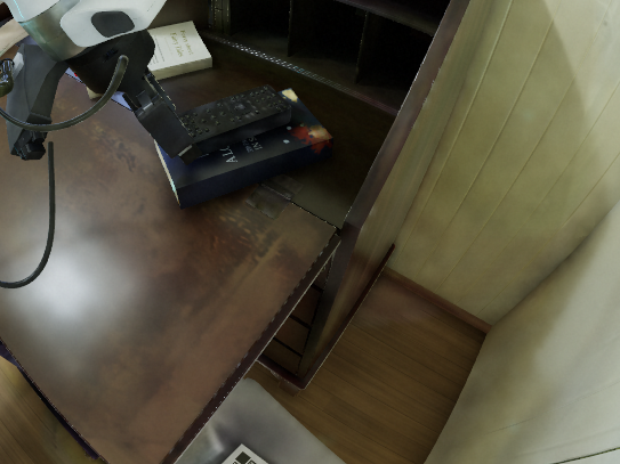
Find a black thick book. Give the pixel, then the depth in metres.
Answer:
(271,151), 0.438 metres

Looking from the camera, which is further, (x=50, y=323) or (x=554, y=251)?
(x=554, y=251)

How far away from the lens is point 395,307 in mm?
1281

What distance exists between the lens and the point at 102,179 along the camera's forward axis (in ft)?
1.462

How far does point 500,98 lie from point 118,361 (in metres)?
0.799

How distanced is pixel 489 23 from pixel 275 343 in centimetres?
77.4

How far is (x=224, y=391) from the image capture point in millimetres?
348

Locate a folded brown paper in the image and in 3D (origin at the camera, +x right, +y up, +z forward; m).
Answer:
(8, 35), at (-0.651, 0.413, 0.612)

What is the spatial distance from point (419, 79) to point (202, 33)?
0.447 m

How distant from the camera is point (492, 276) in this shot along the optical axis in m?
1.089

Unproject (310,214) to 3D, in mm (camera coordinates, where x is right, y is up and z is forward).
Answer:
(0, 18, 430)

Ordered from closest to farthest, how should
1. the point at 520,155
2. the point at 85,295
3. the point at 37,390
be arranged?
the point at 85,295, the point at 520,155, the point at 37,390

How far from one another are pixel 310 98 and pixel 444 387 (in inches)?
38.81

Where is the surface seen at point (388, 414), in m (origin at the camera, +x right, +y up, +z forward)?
(0.233, -0.536, 1.075)

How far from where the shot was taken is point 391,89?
1.888 ft

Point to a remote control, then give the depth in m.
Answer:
[244, 112], 0.435 m

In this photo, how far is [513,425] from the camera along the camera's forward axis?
66.4 cm

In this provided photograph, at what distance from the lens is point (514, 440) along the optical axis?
618 mm

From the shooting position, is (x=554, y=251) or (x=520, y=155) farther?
(x=554, y=251)

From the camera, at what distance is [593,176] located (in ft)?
2.321
